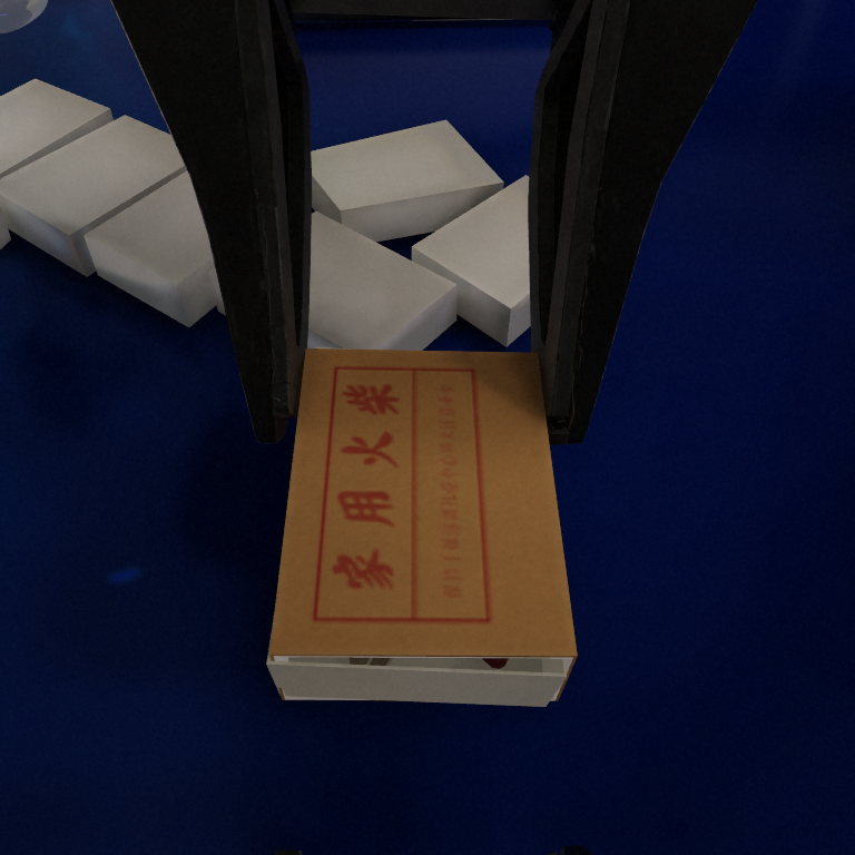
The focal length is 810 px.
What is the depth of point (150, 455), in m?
0.18
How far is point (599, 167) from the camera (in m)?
0.10
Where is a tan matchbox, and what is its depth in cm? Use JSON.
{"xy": [365, 568], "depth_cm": 10.1}
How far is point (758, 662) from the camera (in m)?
0.15
